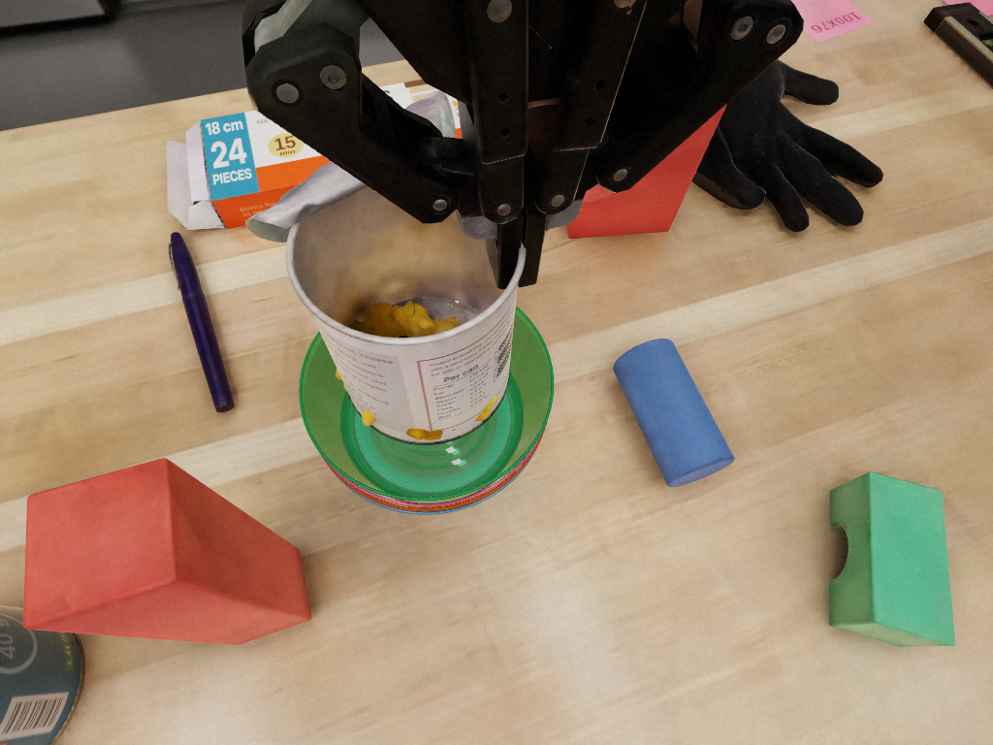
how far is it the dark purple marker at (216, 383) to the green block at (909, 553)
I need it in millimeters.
Straight-line distance, the dark purple marker at (216, 383) to the green block at (909, 553): 375 millimeters.

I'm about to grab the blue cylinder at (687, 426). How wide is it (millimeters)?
In reality, the blue cylinder at (687, 426) is 37 millimeters wide.

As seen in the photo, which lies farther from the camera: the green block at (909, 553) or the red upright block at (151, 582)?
Of the green block at (909, 553) and the red upright block at (151, 582), the one with the larger depth is the green block.

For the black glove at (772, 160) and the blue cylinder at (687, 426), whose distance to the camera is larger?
Of the black glove at (772, 160) and the blue cylinder at (687, 426), the more distant from the viewpoint is the black glove.

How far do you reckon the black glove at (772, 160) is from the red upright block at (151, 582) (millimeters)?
From the black glove at (772, 160) to the red upright block at (151, 582) it is 459 millimeters.

